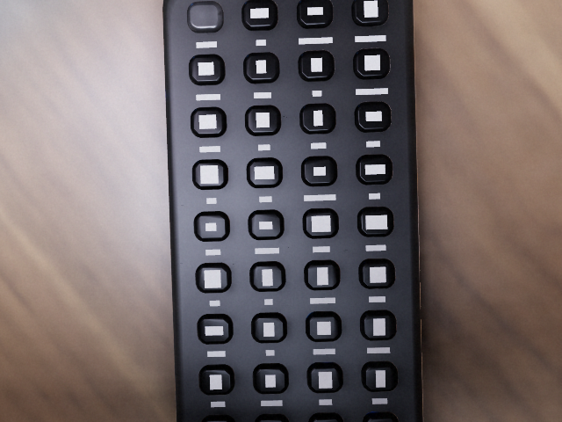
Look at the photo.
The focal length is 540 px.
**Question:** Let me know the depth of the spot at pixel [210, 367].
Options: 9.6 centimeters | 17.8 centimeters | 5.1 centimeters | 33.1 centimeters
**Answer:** 9.6 centimeters

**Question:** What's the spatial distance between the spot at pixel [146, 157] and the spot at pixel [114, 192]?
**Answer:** 1.0 centimeters

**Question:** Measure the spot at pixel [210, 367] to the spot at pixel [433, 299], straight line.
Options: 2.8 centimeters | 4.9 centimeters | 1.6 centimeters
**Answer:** 4.9 centimeters

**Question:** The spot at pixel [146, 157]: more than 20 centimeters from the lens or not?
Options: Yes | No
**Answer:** No

